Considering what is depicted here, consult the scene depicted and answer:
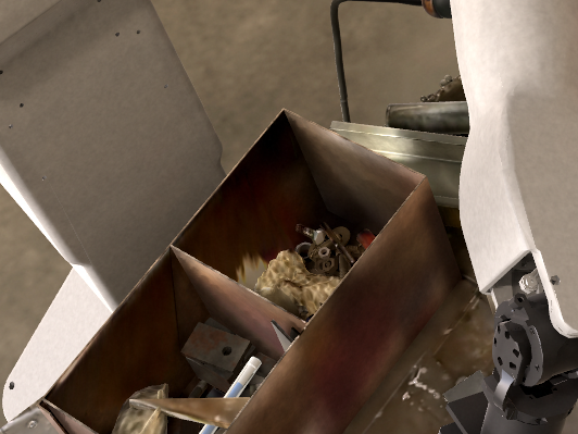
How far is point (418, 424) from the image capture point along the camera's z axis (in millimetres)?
1484

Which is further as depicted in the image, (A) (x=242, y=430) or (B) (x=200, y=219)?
(B) (x=200, y=219)

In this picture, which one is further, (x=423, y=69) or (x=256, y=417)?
(x=423, y=69)

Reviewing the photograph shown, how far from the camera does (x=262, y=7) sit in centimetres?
305.6

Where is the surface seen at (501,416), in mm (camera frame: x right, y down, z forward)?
(151, 142, 1259)

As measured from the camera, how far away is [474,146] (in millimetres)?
1269

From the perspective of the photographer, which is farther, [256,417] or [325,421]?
[325,421]

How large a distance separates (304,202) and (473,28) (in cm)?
35.7

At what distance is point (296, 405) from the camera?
4.639ft

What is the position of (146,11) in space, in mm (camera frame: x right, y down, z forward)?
(-122, -175, 1517)

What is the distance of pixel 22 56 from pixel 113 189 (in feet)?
0.668

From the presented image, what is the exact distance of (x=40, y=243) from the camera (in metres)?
2.892

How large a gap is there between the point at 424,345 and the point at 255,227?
0.585 feet

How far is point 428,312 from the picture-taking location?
1530mm

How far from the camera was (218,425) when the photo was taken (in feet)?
4.777

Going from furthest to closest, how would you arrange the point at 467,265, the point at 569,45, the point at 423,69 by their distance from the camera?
the point at 423,69 → the point at 467,265 → the point at 569,45

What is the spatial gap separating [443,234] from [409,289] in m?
0.056

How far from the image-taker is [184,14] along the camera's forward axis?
309.4 centimetres

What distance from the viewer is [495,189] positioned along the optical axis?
1223mm

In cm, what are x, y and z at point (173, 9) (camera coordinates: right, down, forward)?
(-20.3, -36.3, 310.9)

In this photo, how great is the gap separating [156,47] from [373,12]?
1.467m

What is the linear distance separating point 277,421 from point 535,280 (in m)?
0.296

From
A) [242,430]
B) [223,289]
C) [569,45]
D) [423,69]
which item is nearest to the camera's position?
[569,45]
